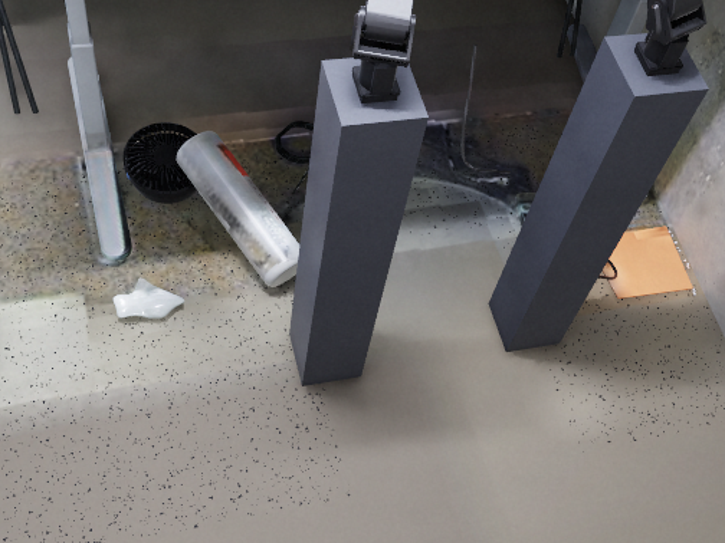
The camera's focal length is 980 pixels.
Prompt: What distance is the orange sheet at column 645, row 254 from the camera at in m? Number only.
Response: 2.56

Prompt: Depth to pixel column 295, row 118, please. I need it in m. Number only.
Response: 2.68

Prompt: What depth would a depth sensor at the camera report for pixel column 591, row 243 in m? Number only.
Response: 2.00

Prompt: How far into the scene is pixel column 489, row 325, counting from the camera in m? Number only.
Response: 2.38

